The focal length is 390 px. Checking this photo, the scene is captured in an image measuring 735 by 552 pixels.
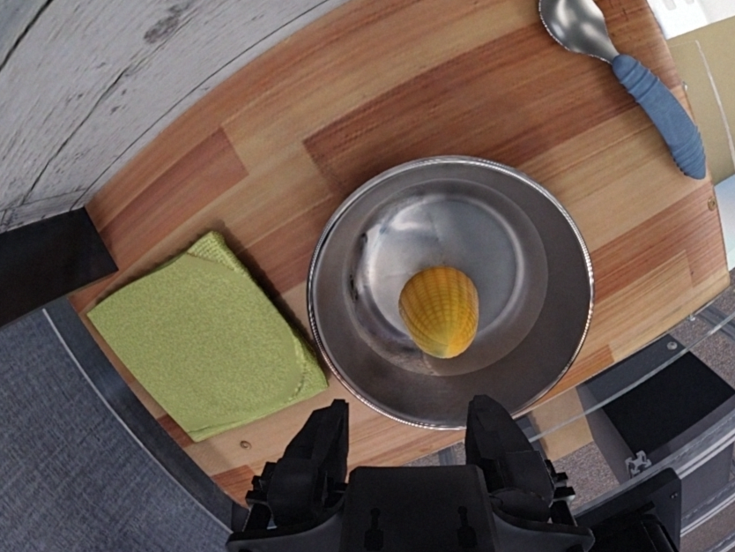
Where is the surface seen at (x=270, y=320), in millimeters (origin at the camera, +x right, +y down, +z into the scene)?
(-49, 23, 195)

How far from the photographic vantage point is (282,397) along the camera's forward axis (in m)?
0.210

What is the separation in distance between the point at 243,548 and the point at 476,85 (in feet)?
0.641

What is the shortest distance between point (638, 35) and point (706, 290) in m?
0.161

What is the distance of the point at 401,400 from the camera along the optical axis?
173 mm

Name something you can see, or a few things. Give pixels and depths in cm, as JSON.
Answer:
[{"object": "green cloth", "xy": [176, 331], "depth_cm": 20.2}, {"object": "yellow corn", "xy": [436, 315], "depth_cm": 16.0}, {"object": "blue handled spoon", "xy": [561, 14], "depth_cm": 14.3}, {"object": "silver metal pot", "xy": [528, 306], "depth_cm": 18.6}]

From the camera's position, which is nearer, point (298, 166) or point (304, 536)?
point (304, 536)

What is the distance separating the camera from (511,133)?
0.167 m

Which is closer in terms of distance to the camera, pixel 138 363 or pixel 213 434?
pixel 138 363

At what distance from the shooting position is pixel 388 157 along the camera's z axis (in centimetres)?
17.5

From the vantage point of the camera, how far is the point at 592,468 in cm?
90.5

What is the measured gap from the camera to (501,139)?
6.63 inches

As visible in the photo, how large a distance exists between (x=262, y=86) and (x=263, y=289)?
10.0cm

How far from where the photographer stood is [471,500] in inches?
2.49

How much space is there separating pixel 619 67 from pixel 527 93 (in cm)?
5.0

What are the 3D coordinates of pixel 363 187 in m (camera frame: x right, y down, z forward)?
(-0.002, -0.031, 0.134)

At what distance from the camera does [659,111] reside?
0.456 ft

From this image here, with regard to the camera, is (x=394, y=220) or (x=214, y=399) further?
(x=214, y=399)
